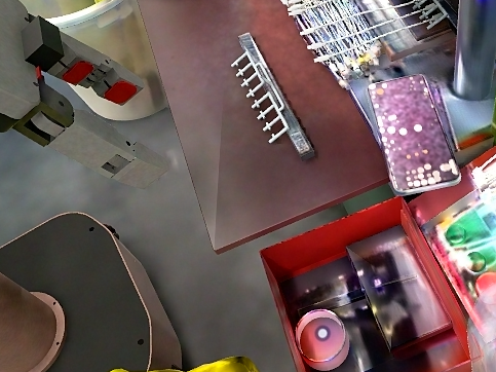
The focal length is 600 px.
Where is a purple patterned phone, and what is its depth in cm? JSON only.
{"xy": [405, 137], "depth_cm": 71.8}
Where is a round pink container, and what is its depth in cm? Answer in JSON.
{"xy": [326, 336], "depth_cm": 70.3}
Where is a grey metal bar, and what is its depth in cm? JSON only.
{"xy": [296, 140], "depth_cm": 74.1}
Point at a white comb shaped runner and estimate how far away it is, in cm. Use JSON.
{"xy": [269, 81], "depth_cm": 78.7}
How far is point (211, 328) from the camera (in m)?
1.439
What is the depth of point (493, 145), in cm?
72.9
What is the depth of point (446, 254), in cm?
68.8
